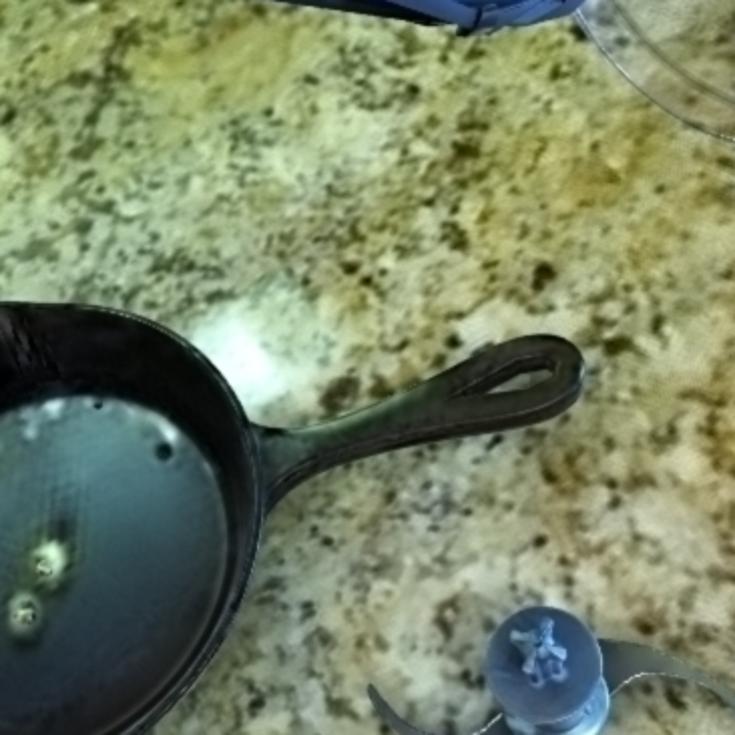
> Distance from the small black skillet at pixel (93, 442) to the food processor blades at pixel (537, 661) in cm? Just the number.
19.0
> Distance from the spot at pixel (729, 422) to the spot at pixel (83, 25) in cm? Just the number.
31.8
> Distance from the spot at pixel (629, 428) to the spot at pixel (328, 5) in cm? Just the number.
23.4
> Distance from the spot at pixel (350, 637) to the spot at pixel (607, 645) in cm? Just the number.
7.5
